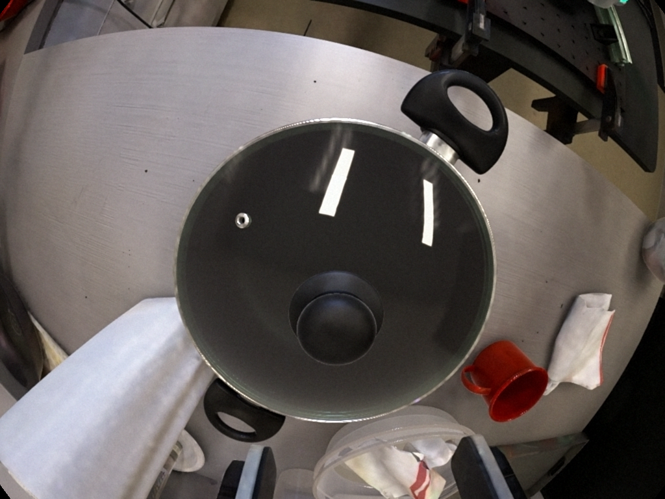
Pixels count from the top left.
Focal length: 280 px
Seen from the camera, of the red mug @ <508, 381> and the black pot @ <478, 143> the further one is the red mug.
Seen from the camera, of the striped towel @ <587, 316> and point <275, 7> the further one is point <275, 7>.
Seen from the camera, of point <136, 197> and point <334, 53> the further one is point <136, 197>.
